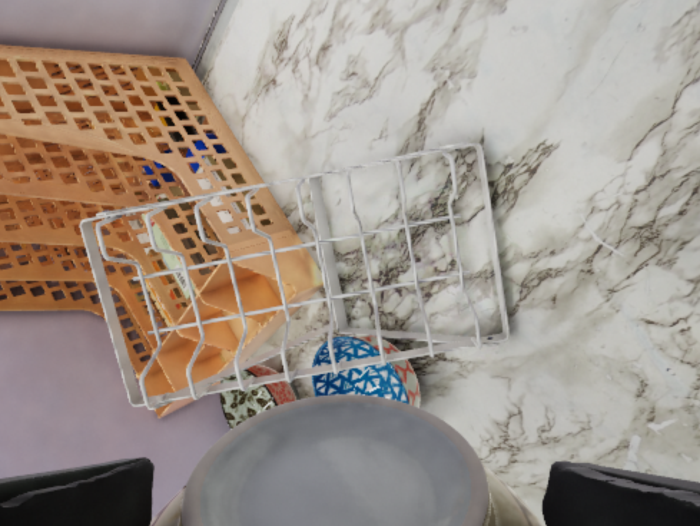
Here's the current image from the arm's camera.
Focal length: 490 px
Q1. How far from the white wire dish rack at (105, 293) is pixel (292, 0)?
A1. roughly 12.2 inches

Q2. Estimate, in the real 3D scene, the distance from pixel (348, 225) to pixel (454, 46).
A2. Best guess: 7.5 inches.

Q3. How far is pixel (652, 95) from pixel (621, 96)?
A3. It's about 0.7 inches.

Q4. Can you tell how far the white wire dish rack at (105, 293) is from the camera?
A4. Around 15.8 inches.

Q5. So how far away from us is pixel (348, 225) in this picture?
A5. Close to 19.2 inches.

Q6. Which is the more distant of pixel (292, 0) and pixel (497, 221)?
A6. Pixel (292, 0) is the more distant one.

